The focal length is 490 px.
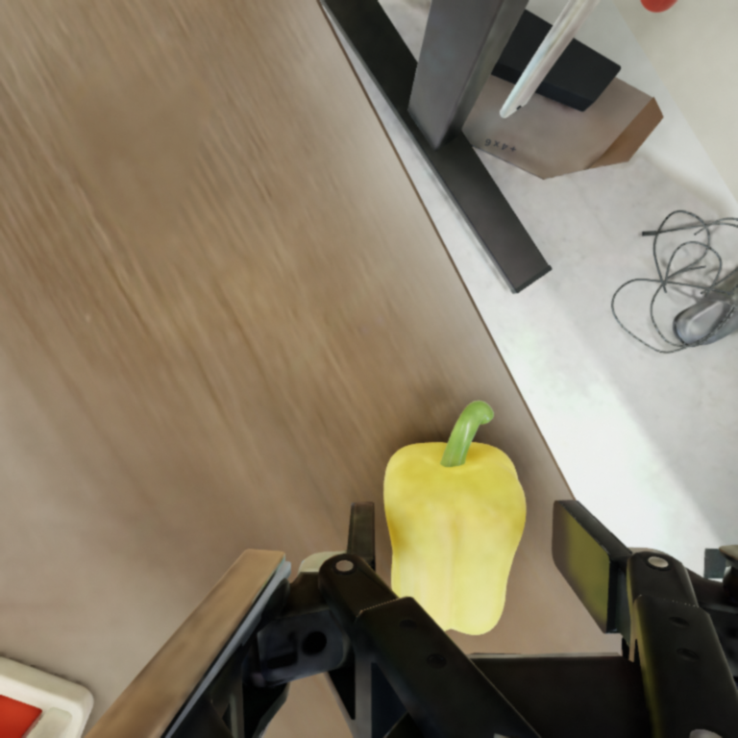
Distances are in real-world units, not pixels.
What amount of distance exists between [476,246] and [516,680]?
0.852 m

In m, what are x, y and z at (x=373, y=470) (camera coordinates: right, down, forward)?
(0.002, 0.038, 0.185)

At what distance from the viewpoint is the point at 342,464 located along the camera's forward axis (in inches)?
7.29

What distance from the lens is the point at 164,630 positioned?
19.3 cm

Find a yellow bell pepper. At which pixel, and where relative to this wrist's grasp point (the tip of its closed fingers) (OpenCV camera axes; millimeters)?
(438, 496), offset (-10, -14, -21)

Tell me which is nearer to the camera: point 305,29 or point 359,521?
point 359,521

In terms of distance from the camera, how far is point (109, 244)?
175mm

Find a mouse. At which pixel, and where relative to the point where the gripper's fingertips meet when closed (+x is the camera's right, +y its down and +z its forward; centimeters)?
(709, 318), offset (56.6, -13.9, 69.8)

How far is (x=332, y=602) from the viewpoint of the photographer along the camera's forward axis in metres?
0.105

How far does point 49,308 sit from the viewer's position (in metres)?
0.177

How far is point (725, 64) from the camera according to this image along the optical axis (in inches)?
33.25

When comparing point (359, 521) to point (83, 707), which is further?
point (83, 707)

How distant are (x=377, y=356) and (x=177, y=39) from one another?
127 mm

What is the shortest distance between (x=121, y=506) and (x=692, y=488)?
103.6 cm

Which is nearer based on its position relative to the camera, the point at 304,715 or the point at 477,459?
the point at 477,459

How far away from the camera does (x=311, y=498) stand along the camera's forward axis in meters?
0.187

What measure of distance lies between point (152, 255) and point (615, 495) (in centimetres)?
96.8

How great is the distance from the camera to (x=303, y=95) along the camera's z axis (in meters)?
0.169

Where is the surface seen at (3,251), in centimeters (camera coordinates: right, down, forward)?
(-13.0, -4.2, 17.5)
